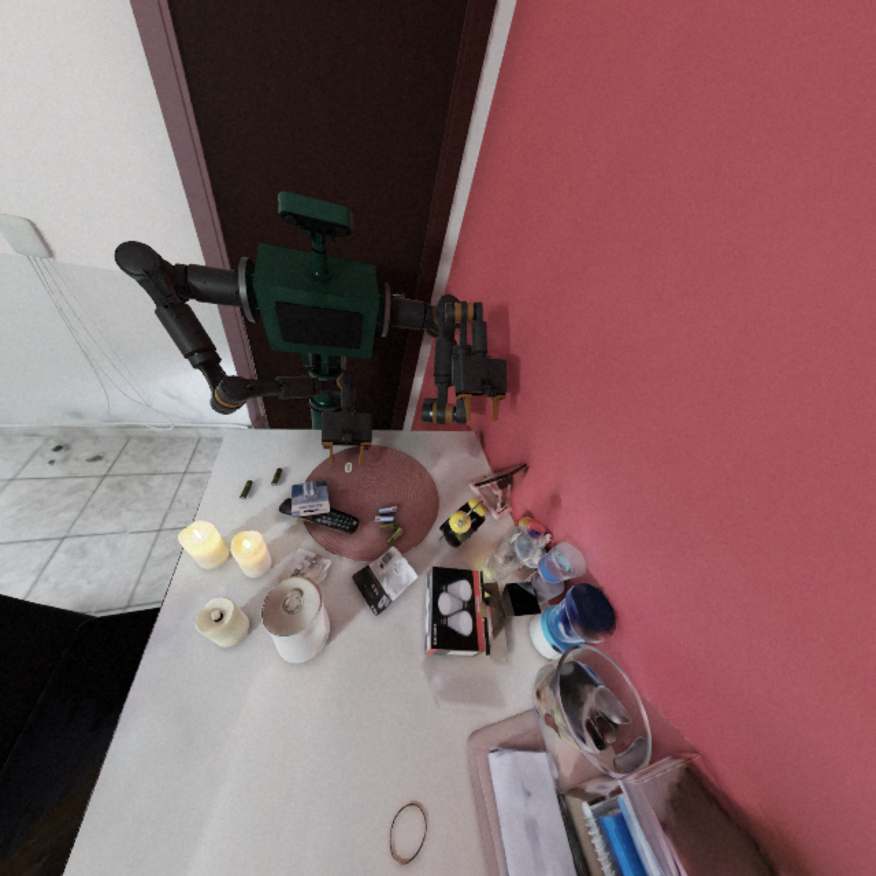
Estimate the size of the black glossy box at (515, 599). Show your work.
True size ≈ 7.6 cm
Edge pixels: (502, 601), (536, 597)
Size in the image = √((536 - 502)² + (601 - 597)²) = 34 px
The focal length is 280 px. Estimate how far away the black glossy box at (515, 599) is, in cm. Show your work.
Distance from the camera = focal length × true size / size in the image = 280 × 7.6 / 34 = 62.6 cm
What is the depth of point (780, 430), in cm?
34.3
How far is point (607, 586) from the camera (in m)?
0.565
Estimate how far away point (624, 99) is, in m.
0.531
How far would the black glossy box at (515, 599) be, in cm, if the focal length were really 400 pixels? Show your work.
Distance from the camera = focal length × true size / size in the image = 400 × 7.6 / 34 = 89.4 cm
